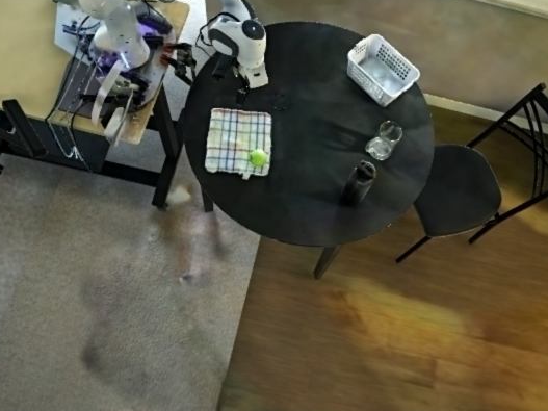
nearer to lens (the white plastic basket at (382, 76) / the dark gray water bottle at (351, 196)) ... the dark gray water bottle
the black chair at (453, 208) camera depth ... 2.25 m
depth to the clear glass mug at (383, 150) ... 1.93 m
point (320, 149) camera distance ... 2.00 m
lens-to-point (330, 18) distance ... 2.58 m
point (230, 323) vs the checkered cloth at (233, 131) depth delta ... 0.47 m
